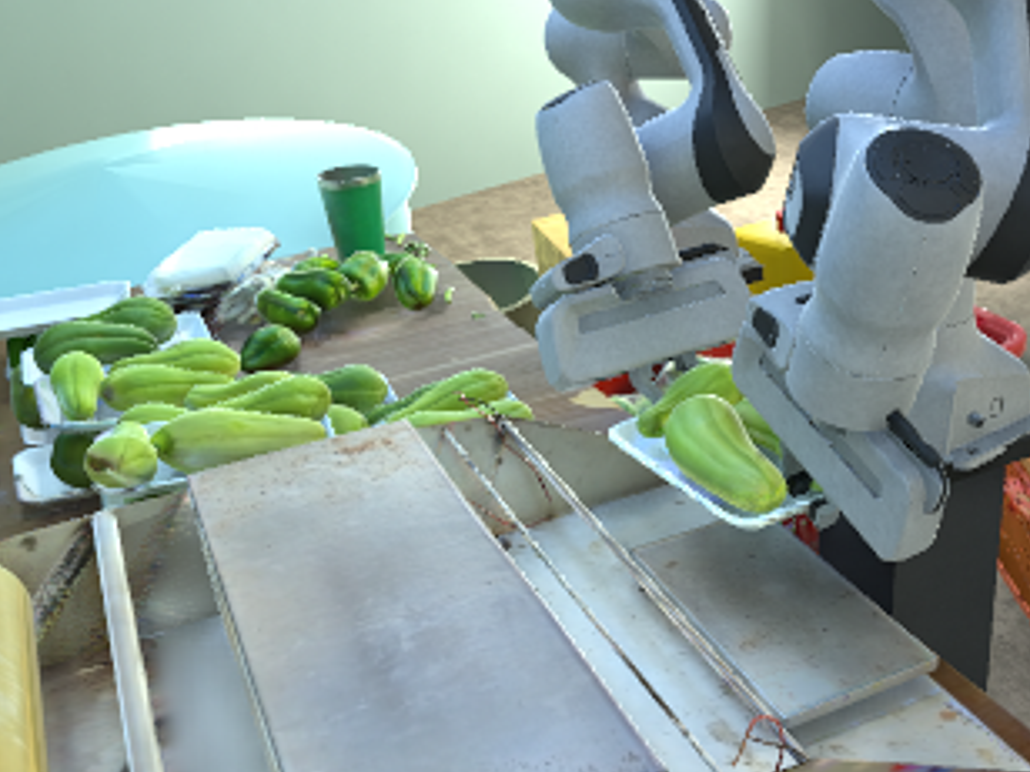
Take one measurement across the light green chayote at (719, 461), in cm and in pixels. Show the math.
True size: about 5.1 cm
Edge pixels: (693, 480), (748, 441)
Size in pixels = sqrt((748 - 693)^2 + (480 - 441)^2) = 67 px
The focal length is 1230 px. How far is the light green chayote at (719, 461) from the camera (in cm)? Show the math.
Depth = focal length * true size / size in pixels = 1230 * 5.1 / 67 = 93.6 cm
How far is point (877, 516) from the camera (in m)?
0.808
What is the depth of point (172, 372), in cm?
130.6
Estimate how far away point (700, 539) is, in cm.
110.6
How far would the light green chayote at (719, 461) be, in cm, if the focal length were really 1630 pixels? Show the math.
Depth = focal length * true size / size in pixels = 1630 * 5.1 / 67 = 124.1 cm
